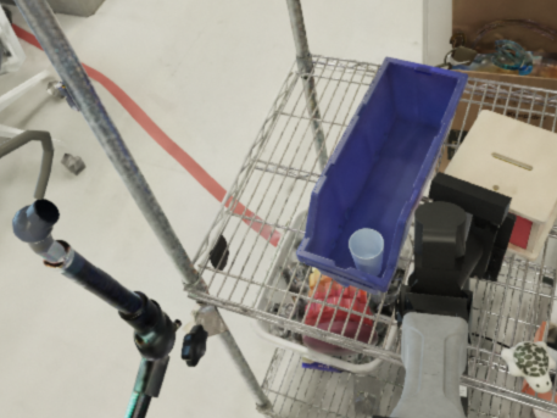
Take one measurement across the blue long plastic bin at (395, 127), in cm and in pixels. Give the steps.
Real size ≈ 14.3 cm
Edges: (332, 152), (426, 188)
Size in the image = √((426 - 332)² + (188 - 152)²) = 101 px
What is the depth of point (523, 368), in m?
0.836
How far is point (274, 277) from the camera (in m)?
1.522
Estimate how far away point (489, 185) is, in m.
0.908
